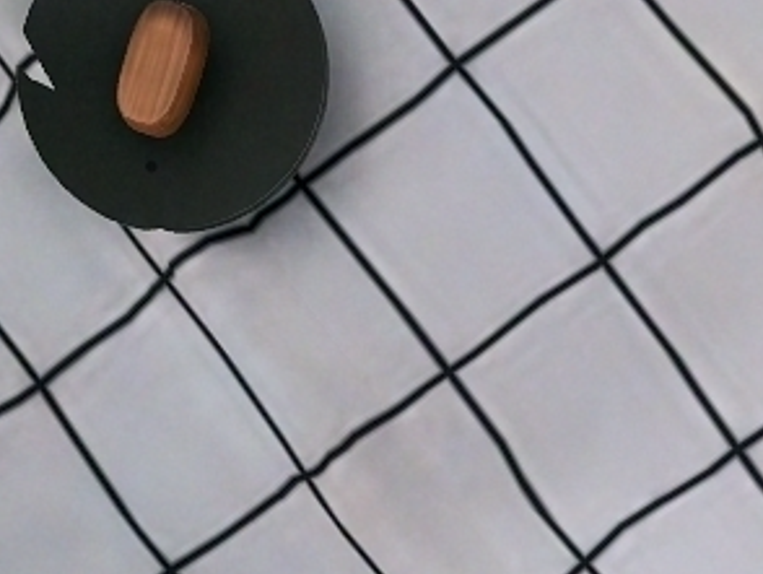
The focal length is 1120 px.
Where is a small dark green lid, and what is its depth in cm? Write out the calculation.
Pixel: (206, 66)
Edge pixels: (15, 74), (329, 74)
Apparent size = 329 - 15 = 314 px
Real size: about 6.0 cm
Distance from the camera = focal length * real size / apparent size = 1120 * 6.0 / 314 = 21.4 cm
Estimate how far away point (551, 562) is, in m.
0.225
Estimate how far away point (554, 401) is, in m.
0.223
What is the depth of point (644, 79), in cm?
22.1
